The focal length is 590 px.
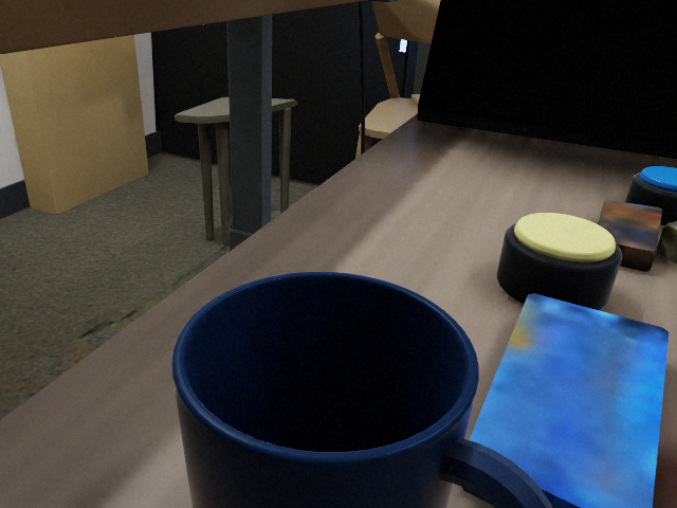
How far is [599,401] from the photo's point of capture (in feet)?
0.79

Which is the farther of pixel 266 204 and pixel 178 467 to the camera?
pixel 266 204

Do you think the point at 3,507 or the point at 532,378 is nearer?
the point at 3,507

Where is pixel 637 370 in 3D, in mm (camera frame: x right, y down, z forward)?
(133, 52, 261)

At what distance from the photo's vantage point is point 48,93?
1915mm

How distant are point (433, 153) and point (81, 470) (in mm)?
447

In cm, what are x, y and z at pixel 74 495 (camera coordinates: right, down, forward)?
(-9.4, 8.6, 21.0)

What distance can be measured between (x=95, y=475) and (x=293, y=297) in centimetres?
11.0

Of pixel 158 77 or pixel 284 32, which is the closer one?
pixel 284 32

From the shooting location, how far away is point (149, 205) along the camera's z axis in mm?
2170

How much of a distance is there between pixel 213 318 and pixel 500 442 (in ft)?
0.40

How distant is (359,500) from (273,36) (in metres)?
2.29

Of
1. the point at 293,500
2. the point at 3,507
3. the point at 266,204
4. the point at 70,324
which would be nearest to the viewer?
the point at 293,500

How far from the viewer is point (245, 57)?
0.98 meters

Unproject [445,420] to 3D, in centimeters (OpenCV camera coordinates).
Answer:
(2.3, 3.6, 12.6)

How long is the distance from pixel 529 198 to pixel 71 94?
6.291 feet

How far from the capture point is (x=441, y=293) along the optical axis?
0.35 m

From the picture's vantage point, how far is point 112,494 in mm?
211

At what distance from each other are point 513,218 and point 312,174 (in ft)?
6.53

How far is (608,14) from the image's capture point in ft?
1.62

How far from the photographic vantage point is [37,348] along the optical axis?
1.40 m

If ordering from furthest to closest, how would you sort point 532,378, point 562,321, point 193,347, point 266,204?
point 266,204, point 562,321, point 532,378, point 193,347

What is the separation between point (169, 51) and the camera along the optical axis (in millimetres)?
2437
